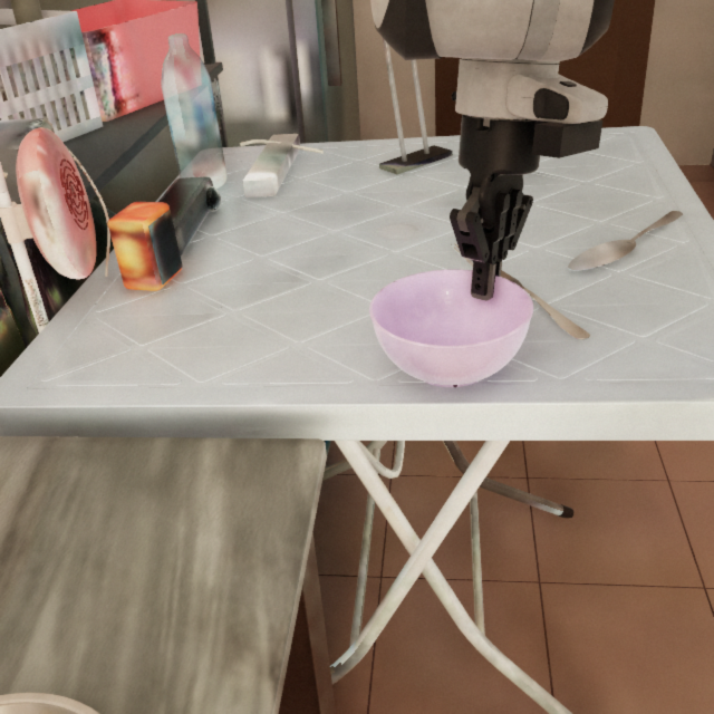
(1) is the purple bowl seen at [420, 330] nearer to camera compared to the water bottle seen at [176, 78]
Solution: Yes.
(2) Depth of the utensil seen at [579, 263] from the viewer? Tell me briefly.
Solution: Around 0.94 metres.
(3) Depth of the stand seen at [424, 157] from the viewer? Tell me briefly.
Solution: Maybe 1.30 metres.
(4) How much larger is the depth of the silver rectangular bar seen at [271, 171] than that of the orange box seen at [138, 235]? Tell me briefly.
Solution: 0.30 metres behind.
